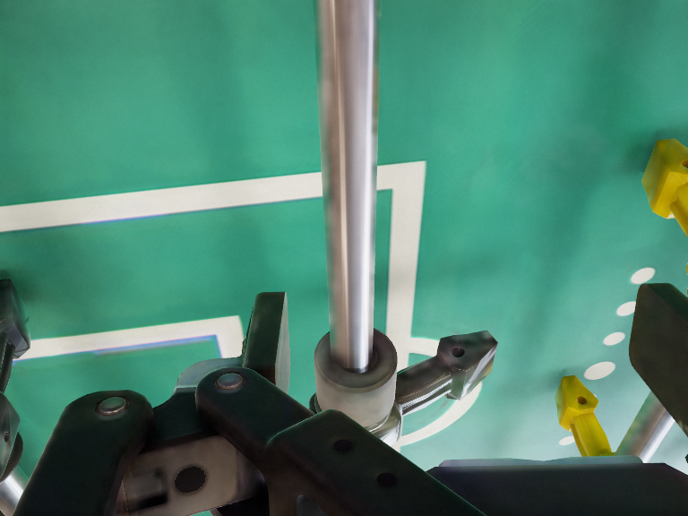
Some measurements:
**Question:** From where this photo was taken, how far away is the foosball stick located at [348, 189] (metres)? Format: JSON
**Answer:** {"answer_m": 0.186}

**Question:** Is the spot at pixel [618, 162] nearer than 0.2 metres to the camera or not? Format: JSON
**Answer:** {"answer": false}

**Question:** Find the depth of the spot at pixel [513, 261]. Use metres. Format: JSON
**Answer:** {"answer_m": 0.347}

**Question:** What's the distance to the spot at pixel [495, 36] from the camera position (metres)? Format: JSON
**Answer:** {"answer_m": 0.252}

**Question:** Could you estimate how far the spot at pixel [202, 206] is from the camera (metres)? Format: JSON
**Answer:** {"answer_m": 0.290}

**Question:** What's the front-to-back distance from the spot at pixel [681, 141] to the spot at pixel [675, 460], relative to the camera (metres)? Format: JSON
**Answer:** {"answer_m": 0.262}

